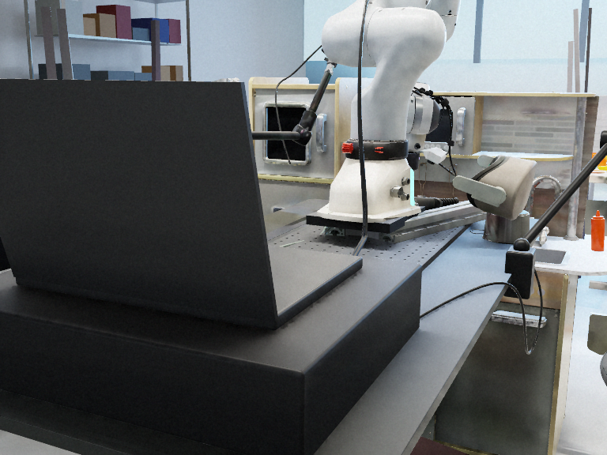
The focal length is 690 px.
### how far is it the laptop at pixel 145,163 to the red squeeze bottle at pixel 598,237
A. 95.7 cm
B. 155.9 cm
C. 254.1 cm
B

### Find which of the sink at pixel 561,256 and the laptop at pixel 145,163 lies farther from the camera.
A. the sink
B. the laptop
A

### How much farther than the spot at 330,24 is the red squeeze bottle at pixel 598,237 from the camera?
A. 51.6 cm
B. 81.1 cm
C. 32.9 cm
A

